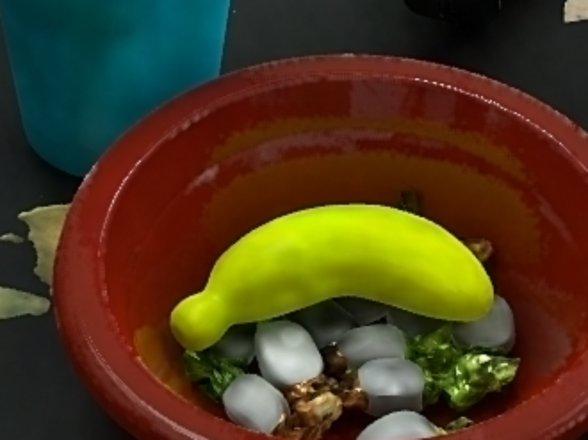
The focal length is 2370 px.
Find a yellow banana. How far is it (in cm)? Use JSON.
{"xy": [416, 277], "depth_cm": 71.1}
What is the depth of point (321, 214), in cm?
71.5
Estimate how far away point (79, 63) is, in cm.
73.8
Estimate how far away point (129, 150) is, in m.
0.719
